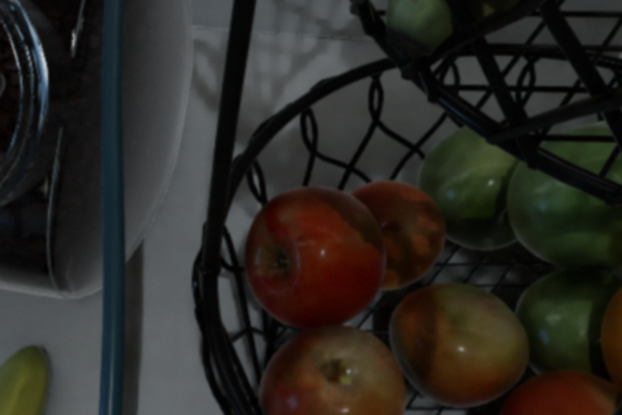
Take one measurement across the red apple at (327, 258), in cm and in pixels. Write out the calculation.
Actual size: about 6.5 cm
Opposite edges: (243, 258), (386, 258)
Size in pixels = 386 - 243 = 143 px
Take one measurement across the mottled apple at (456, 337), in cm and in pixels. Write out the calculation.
Actual size: about 5.7 cm
Opposite edges: (428, 286), (491, 401)
Size in pixels = sqrt((491 - 428)^2 + (401 - 286)^2) = 131 px
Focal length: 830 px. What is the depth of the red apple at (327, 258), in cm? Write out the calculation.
Distance = focal length * actual size / size in pixels = 830 * 6.5 / 143 = 37.7 cm
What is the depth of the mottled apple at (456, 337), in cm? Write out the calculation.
Distance = focal length * actual size / size in pixels = 830 * 5.7 / 131 = 36.1 cm
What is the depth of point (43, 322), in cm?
45.4
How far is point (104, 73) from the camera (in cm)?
33.4
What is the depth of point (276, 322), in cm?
43.3
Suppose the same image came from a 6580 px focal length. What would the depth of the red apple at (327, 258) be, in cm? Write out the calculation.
Distance = focal length * actual size / size in pixels = 6580 * 6.5 / 143 = 299.1 cm
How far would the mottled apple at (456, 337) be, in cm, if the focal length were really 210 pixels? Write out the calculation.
Distance = focal length * actual size / size in pixels = 210 * 5.7 / 131 = 9.1 cm
